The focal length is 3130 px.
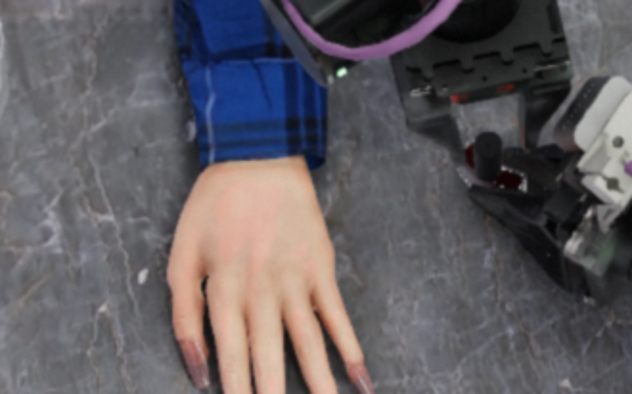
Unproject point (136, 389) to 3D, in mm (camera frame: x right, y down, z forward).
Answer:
(-95, 102, 1674)

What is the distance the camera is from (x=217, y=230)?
1.663 meters

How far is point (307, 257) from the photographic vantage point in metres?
1.657

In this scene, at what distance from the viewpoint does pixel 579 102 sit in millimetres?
1541

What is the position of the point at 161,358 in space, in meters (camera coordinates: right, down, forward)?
(-0.082, 0.086, 1.679)

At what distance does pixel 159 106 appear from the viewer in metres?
1.729

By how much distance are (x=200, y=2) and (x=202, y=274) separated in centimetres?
14.6

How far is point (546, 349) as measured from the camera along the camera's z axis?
1664 millimetres

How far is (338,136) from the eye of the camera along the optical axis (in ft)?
5.626

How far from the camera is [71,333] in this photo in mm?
1688

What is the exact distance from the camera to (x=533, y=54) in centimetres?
152.8

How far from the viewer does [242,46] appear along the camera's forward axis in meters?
1.672

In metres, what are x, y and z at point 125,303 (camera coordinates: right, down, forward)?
(-0.102, 0.057, 1.691)
